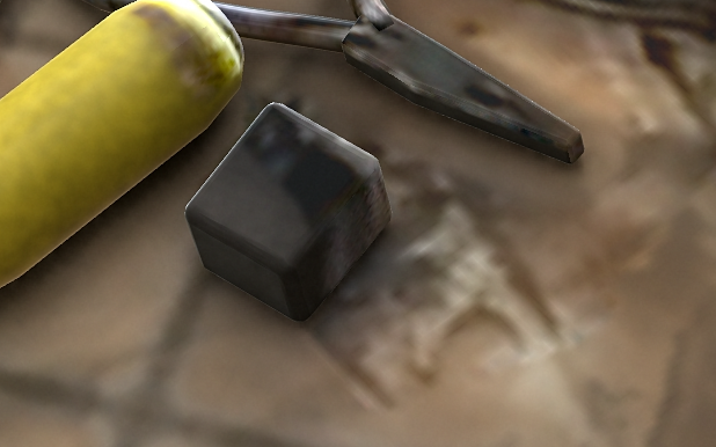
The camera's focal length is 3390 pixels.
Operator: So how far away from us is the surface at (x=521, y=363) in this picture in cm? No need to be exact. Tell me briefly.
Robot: Looks like 57 centimeters.
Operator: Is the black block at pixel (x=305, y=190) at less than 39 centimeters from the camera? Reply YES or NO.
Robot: NO
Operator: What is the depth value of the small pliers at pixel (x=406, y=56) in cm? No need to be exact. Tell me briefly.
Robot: Maybe 60 centimeters.
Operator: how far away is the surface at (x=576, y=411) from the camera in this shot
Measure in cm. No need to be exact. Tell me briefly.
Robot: Somewhere near 56 centimeters.
